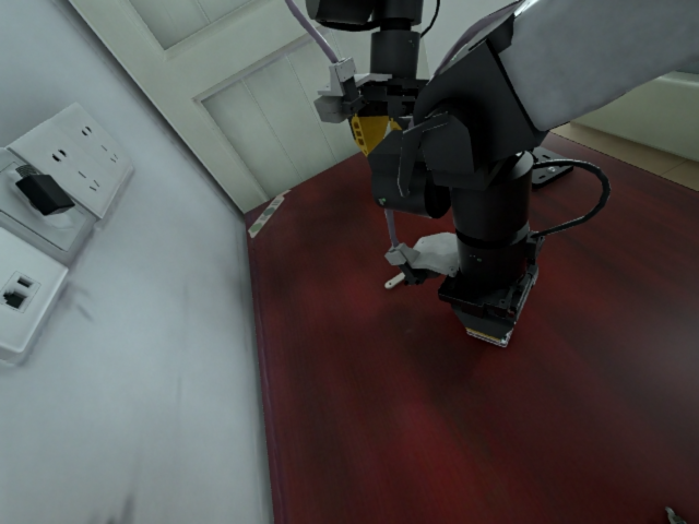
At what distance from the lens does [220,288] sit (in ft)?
1.679

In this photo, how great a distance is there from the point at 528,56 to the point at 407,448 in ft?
1.104

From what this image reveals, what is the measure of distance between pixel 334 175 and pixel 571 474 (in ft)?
2.142

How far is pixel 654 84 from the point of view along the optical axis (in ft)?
4.016

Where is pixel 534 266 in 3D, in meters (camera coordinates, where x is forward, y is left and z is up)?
(0.288, -0.176, -0.005)

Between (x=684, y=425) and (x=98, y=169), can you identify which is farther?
(x=98, y=169)

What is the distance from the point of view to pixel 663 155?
1310 millimetres

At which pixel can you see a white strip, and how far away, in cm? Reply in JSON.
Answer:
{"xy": [271, 211], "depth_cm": 72.8}

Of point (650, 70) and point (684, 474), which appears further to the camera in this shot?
point (684, 474)

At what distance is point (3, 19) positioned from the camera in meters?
0.356

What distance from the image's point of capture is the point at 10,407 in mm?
181

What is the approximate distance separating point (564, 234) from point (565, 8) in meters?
0.357

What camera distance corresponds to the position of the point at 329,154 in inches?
30.74

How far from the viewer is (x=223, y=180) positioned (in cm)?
73.8

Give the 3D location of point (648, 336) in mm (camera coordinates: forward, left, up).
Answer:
(298, -294, -74)

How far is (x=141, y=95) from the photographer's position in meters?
0.634

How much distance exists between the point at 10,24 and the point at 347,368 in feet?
1.923

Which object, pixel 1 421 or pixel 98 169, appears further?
pixel 98 169
